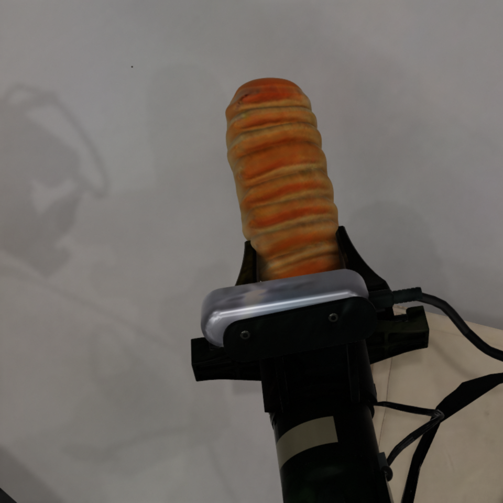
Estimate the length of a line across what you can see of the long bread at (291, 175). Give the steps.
Real size ≈ 6.3 cm
Edges: (235, 187), (326, 168)
Size in pixels = √((326 − 235)² + (187 − 168)²) = 93 px
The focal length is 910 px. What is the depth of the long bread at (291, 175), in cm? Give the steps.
Depth = focal length × real size ÷ size in pixels = 910 × 6.3 ÷ 93 = 61.6 cm
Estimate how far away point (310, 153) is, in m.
0.611
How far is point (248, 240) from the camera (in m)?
0.610
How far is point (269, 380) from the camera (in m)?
0.520
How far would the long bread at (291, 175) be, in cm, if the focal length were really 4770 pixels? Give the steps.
Depth = focal length × real size ÷ size in pixels = 4770 × 6.3 ÷ 93 = 323.1 cm
